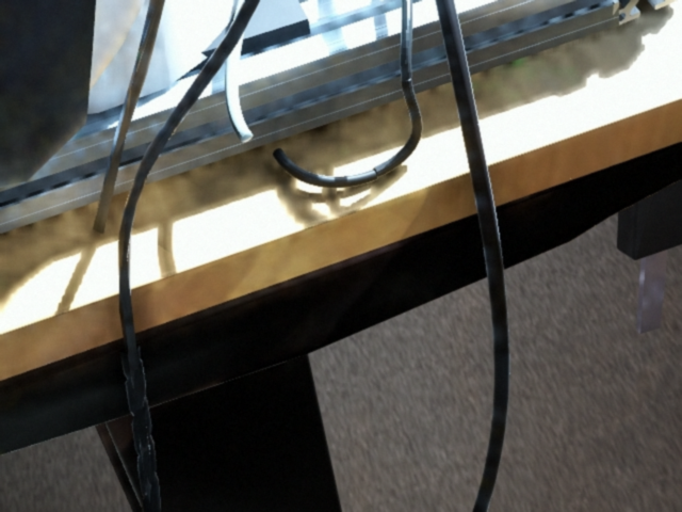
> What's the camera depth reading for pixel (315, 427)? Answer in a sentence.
The camera is 69.6 centimeters from pixel (315, 427).
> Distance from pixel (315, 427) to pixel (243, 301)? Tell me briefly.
~14.1 centimeters
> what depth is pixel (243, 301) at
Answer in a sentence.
The camera is 57.6 centimeters from pixel (243, 301).
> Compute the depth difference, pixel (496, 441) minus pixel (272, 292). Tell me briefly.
About 10.5 centimeters further away.
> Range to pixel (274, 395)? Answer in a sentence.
It's 66.4 centimeters away.
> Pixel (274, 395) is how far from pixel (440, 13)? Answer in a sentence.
It's about 21.9 centimeters.
